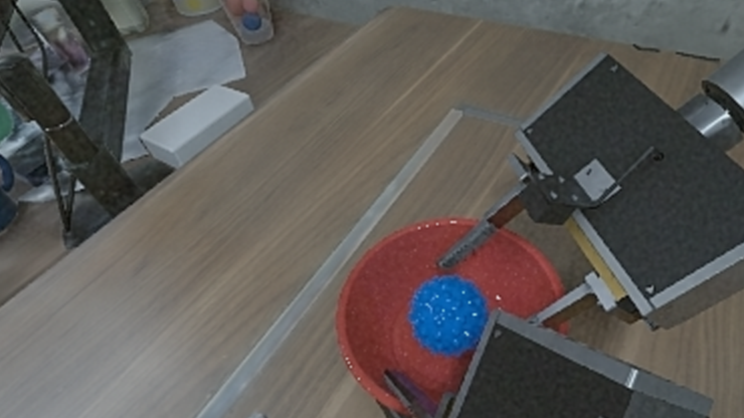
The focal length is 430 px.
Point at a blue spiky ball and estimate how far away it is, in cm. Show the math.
Pixel: (457, 320)
Edges: (433, 353), (461, 279)
Span in pixels = √((461 - 433)² + (353 - 279)²) = 79 px
Actual span ≈ 5.8 cm
Distance = focal length × actual span / span in pixels = 430 × 5.8 / 79 = 31.6 cm
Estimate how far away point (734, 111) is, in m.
0.23
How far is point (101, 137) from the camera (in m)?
0.51
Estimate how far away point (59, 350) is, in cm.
37.9
